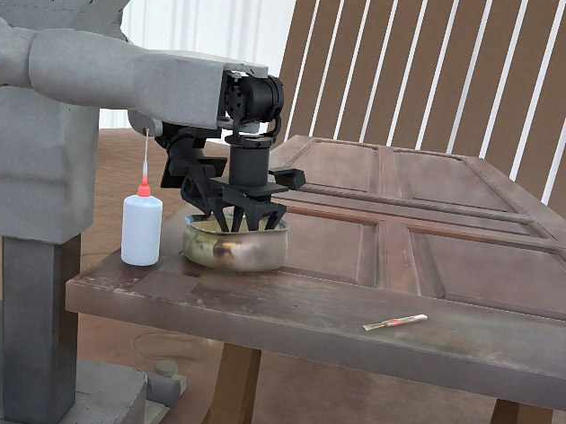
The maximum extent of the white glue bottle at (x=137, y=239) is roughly 9.6 cm.
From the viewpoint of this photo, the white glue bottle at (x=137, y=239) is 82.4 cm away.
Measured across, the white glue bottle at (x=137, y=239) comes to 5.3 cm.
